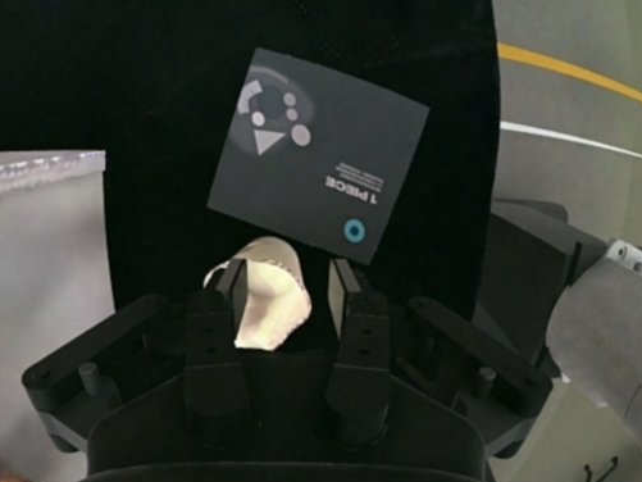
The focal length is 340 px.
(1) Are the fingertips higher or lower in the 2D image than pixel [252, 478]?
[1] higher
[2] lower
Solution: [1]
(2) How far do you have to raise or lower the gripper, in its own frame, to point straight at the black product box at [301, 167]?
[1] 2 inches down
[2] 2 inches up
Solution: [2]
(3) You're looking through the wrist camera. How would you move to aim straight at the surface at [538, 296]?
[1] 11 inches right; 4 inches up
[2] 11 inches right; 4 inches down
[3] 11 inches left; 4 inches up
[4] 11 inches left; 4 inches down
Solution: [2]
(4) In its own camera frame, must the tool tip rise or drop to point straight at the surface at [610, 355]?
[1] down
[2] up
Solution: [1]
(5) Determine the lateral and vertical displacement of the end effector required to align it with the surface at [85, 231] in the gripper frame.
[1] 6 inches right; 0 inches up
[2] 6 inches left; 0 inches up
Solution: [2]
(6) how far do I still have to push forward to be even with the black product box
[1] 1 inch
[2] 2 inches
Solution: [2]
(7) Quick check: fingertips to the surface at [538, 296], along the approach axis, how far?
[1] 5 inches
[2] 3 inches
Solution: [1]
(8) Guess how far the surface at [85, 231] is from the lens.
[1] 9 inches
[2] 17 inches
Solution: [1]
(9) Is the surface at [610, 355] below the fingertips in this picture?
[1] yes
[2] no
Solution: [1]
